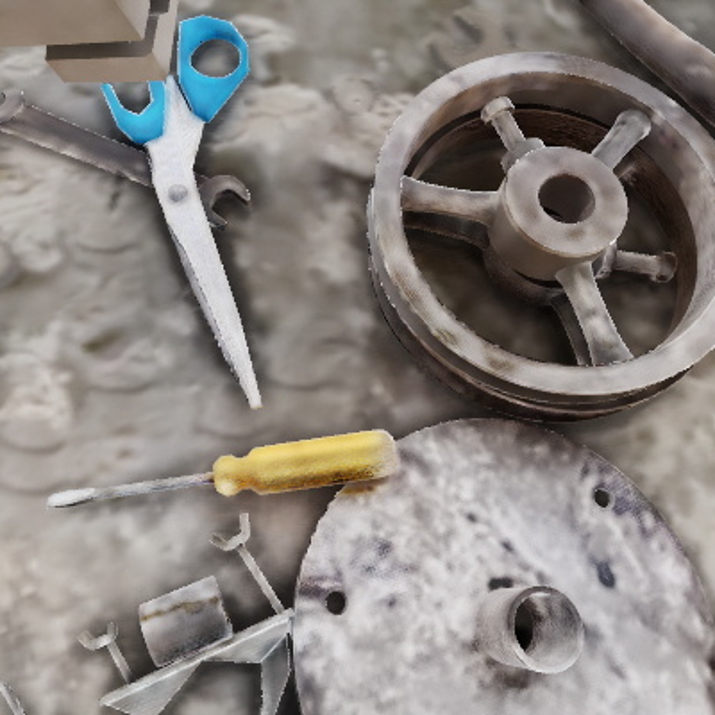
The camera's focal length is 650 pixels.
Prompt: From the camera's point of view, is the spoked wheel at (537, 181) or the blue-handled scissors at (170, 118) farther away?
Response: The blue-handled scissors.

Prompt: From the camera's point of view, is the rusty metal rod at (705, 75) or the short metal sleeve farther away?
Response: The rusty metal rod.

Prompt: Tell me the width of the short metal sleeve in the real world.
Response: About 1.1 in.

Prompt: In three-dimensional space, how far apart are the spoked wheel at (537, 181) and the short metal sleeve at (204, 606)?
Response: About 7.6 in.

